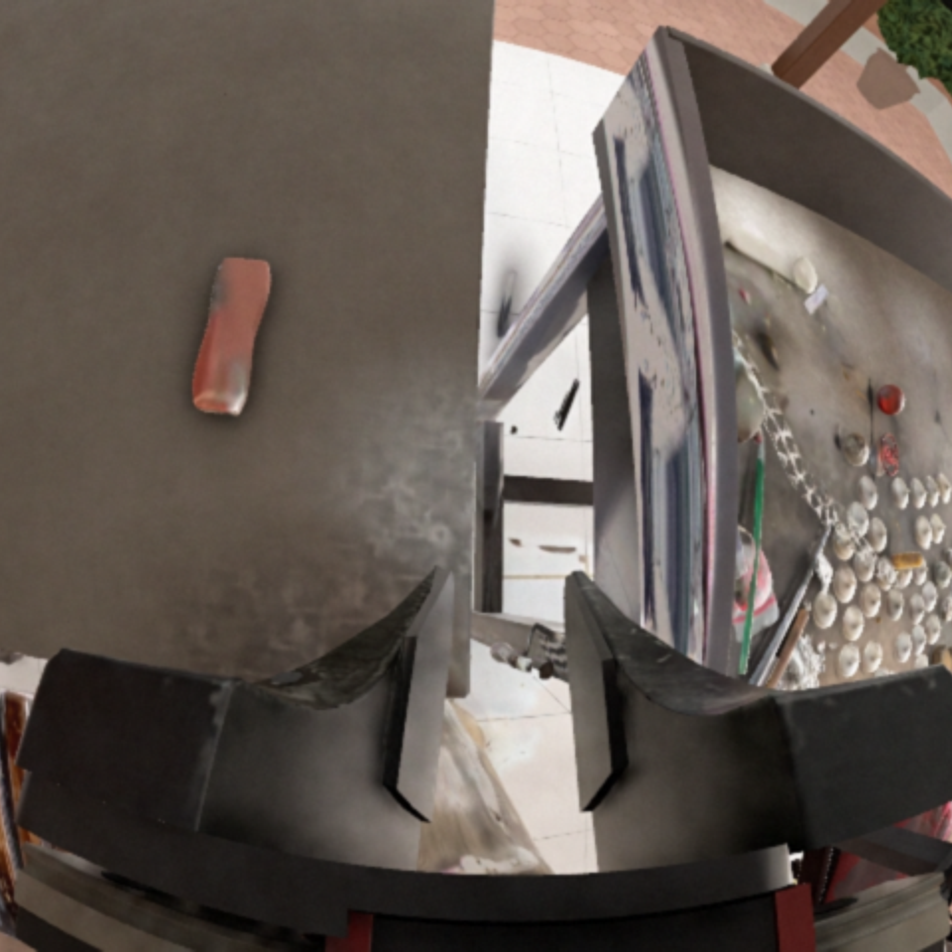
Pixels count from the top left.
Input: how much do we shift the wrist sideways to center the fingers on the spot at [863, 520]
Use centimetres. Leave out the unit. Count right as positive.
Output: 28.7
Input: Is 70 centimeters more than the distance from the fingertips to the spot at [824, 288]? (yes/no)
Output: Yes.
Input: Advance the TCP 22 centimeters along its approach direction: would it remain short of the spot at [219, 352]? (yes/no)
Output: No.
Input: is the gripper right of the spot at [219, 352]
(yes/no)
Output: Yes.
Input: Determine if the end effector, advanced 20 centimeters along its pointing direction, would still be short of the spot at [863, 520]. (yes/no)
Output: No.
